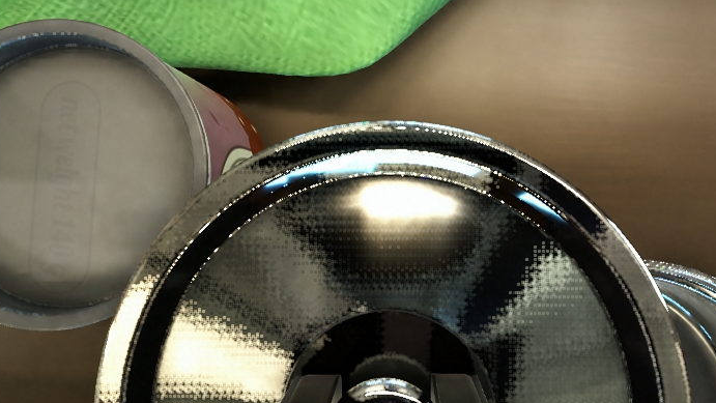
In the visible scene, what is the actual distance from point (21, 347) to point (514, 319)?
0.519 ft

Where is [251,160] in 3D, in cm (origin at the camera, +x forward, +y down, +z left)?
(9.0, -0.7, 1.8)

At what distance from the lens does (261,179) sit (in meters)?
0.089

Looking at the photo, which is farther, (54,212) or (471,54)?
(471,54)

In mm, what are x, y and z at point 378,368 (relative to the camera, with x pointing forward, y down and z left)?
(86, 27, -4)

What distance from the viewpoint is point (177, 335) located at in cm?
9.3

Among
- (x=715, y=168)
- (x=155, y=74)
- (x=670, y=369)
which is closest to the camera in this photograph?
(x=670, y=369)

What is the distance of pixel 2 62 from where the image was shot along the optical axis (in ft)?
0.399

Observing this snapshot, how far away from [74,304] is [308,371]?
0.209 feet

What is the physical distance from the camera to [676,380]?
8.1 centimetres

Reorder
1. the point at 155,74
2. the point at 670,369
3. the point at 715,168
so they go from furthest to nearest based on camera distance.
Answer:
the point at 715,168
the point at 155,74
the point at 670,369

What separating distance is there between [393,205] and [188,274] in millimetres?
37

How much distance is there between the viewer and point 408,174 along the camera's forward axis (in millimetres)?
90

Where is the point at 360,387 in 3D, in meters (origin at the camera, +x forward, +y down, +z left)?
(0.078, 0.027, -0.001)

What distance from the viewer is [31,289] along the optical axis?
0.398ft

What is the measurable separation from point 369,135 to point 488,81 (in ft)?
0.289

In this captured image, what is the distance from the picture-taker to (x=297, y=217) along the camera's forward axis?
0.091 m

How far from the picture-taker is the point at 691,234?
0.155 metres

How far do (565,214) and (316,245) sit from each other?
1.66 inches

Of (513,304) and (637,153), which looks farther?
(637,153)

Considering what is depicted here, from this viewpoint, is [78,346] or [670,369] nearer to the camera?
[670,369]

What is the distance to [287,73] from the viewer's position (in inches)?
5.73
